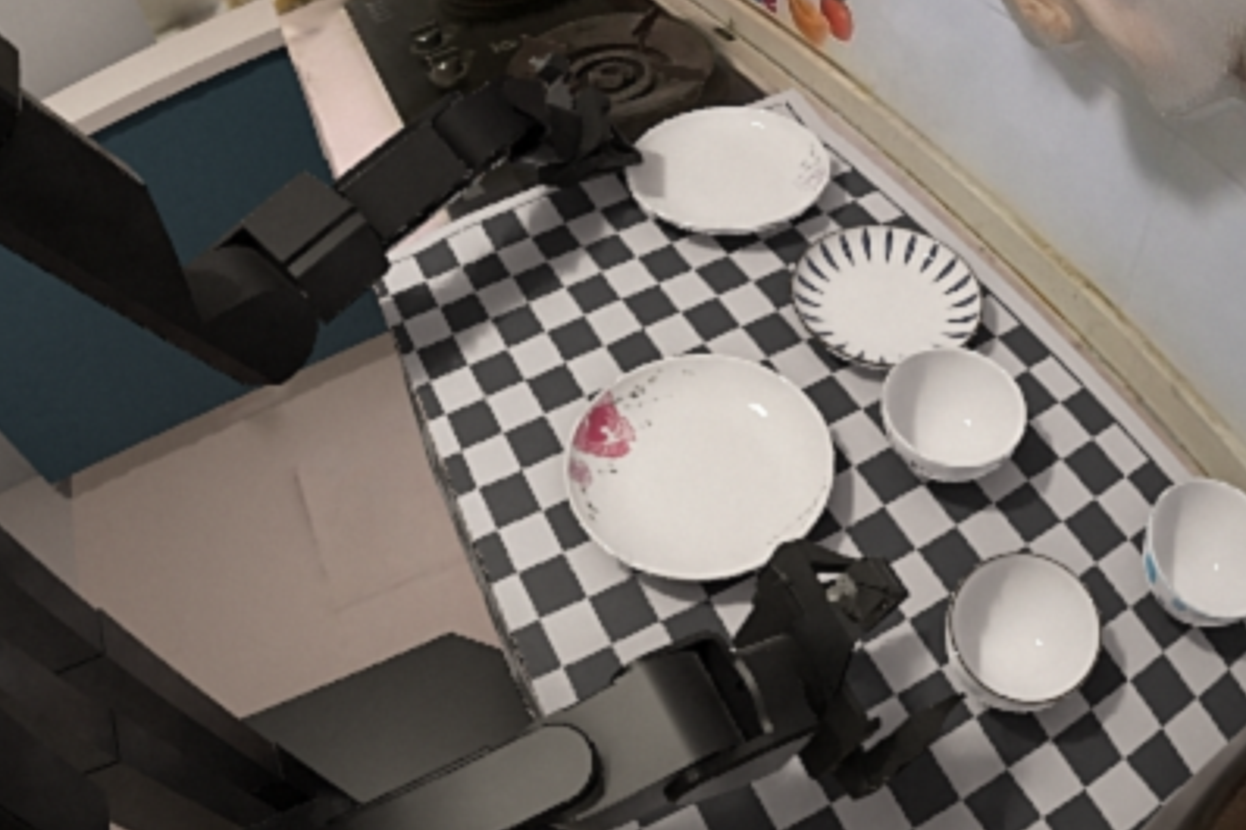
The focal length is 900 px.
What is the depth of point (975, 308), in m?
0.727
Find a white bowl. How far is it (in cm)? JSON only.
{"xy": [937, 389], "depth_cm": 68.1}
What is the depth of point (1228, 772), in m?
0.311
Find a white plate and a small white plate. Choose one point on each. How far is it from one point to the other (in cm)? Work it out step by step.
White plate: pixel (731, 148), depth ≈ 95.3 cm
Small white plate: pixel (884, 280), depth ≈ 78.9 cm
Gap in the image plane ≈ 19.5 cm
Depth gap = 95.3 - 78.9 = 16.4 cm
Straight-line distance = sqrt(gap in the image plane^2 + depth gap^2) = sqrt(19.5^2 + 16.4^2) = 25.5 cm
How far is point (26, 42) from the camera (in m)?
1.410
